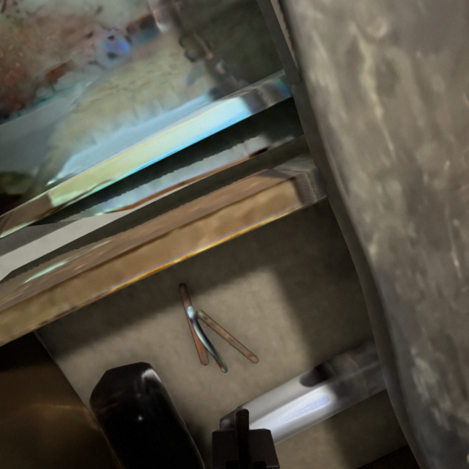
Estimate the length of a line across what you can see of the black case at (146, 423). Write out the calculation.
Real size ≈ 4.2 cm
Edges: (109, 443), (176, 408)
Size in the image = √((176 − 109)² + (443 − 408)²) = 76 px
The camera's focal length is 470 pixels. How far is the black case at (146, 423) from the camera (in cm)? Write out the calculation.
Distance = focal length × real size / size in the image = 470 × 4.2 / 76 = 26.0 cm
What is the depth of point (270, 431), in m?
0.161
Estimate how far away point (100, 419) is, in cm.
26.2
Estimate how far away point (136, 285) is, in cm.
26.0
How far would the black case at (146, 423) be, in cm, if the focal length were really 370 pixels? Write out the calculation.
Distance = focal length × real size / size in the image = 370 × 4.2 / 76 = 20.4 cm
